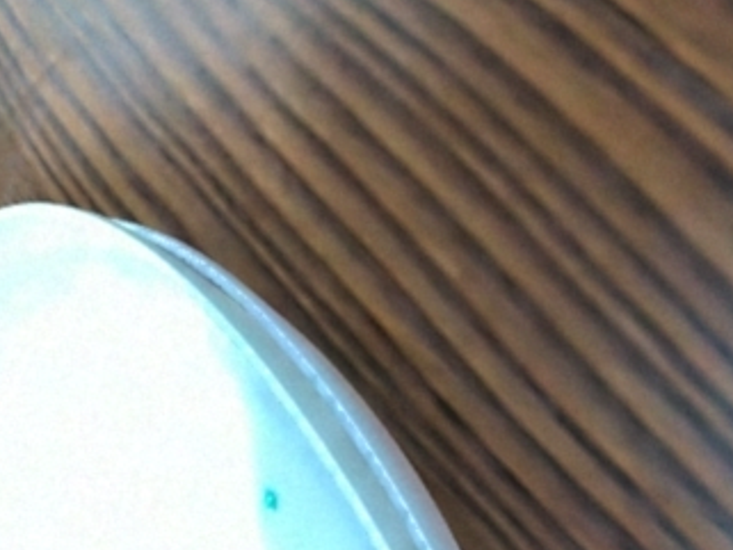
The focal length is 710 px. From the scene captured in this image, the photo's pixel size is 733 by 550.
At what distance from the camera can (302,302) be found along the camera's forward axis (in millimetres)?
127

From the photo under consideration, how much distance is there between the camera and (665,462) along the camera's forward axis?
0.309 ft

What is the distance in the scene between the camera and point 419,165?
11.6 centimetres

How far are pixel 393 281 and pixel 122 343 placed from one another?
0.053 meters

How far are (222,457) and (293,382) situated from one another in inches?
1.47

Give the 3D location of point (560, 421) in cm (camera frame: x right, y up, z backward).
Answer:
(2.9, -2.2, -10.3)

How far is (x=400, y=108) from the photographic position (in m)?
0.118

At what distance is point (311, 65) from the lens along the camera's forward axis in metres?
0.128

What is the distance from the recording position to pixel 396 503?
0.268 ft

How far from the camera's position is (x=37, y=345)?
0.146 m

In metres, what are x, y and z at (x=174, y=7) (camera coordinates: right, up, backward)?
(-0.044, 0.058, -0.148)

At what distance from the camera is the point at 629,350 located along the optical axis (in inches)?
3.84

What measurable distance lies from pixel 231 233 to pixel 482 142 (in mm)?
53
